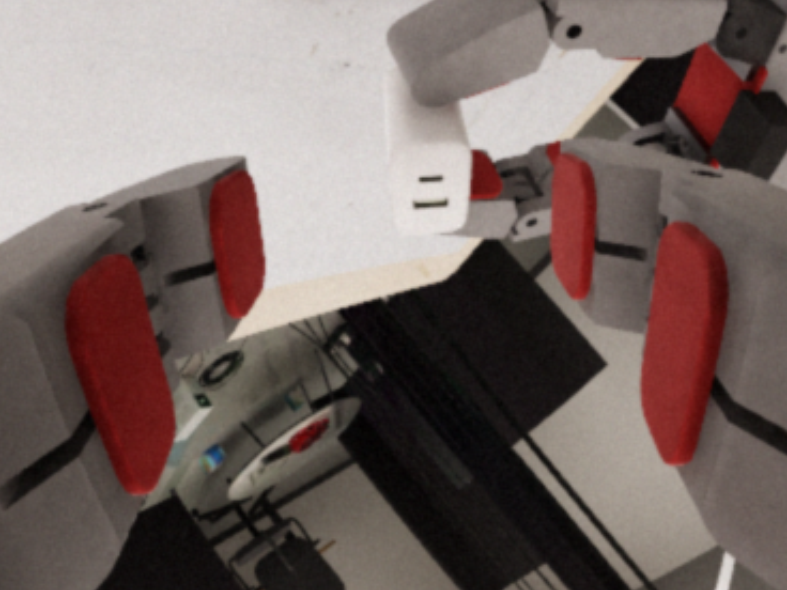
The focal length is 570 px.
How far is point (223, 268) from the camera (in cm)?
10.7
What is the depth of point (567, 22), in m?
0.16
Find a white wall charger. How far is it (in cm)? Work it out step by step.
Position in the image: (430, 165)
Edges: (387, 152), (470, 146)
Apparent size = √((470 - 387)² + (152 - 146)²) = 83 px
True size ≈ 2.7 cm
Distance from the camera = focal length · true size / apparent size = 570 · 2.7 / 83 = 18.5 cm
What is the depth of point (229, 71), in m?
0.24
